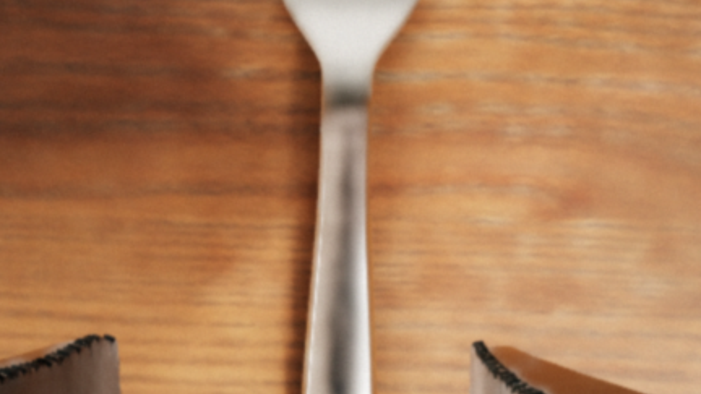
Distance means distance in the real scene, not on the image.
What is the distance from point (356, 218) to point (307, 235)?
13mm

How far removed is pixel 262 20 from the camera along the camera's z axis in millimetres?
155

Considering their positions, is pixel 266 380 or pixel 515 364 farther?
pixel 266 380

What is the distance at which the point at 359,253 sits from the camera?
142 millimetres

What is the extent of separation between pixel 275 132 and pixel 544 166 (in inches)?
1.72

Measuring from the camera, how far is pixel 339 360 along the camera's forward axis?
143 millimetres

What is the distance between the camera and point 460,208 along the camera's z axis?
5.98 inches

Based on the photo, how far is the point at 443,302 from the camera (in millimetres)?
151

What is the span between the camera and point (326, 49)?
14.6cm

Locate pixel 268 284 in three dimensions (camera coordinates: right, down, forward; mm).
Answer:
(-13, 14, 152)

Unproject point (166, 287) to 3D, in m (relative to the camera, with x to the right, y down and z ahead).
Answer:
(-0.029, 0.014, 0.152)

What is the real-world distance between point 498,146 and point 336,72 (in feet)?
0.096

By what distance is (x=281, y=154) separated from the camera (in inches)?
6.03

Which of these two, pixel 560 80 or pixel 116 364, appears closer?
pixel 116 364

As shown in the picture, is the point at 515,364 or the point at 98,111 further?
the point at 98,111

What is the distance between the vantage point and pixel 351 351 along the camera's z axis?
14.3cm

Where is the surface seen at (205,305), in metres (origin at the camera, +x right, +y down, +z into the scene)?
(-0.023, 0.017, 0.152)

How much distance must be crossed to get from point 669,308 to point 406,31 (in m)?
0.061

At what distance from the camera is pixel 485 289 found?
0.151 meters

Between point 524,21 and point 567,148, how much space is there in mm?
22

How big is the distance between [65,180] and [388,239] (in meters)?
0.053
